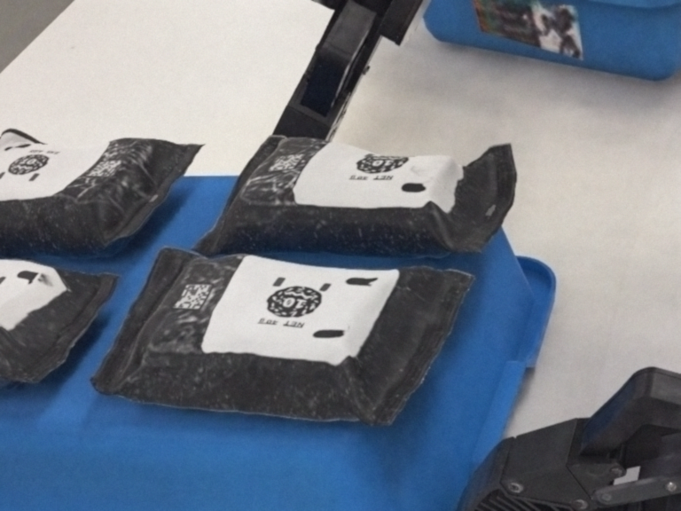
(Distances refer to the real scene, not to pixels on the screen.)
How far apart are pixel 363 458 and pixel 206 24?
0.62 meters

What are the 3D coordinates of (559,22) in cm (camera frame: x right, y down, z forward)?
(13.9, -14.8, 86.2)

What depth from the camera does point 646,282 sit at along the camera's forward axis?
69.5cm

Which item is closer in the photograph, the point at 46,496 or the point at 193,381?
the point at 193,381

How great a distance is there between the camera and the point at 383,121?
88.4 centimetres

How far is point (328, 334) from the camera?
500 mm

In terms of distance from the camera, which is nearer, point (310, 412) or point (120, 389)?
point (310, 412)

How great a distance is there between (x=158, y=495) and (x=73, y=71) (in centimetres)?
56.3

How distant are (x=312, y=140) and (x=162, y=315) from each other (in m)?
0.14

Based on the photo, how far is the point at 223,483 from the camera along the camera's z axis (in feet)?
1.74

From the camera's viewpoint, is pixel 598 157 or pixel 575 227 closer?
pixel 575 227

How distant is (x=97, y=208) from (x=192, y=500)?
0.16 meters

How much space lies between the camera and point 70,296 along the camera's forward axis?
1.925ft

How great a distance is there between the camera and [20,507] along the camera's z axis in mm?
579

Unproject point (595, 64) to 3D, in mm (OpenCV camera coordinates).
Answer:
(164, -123, 872)

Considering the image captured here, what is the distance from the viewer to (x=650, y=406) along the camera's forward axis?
473 mm

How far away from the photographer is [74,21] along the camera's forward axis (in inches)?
44.03

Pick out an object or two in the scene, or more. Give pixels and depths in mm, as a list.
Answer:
- black packet (375, 205): 581 mm
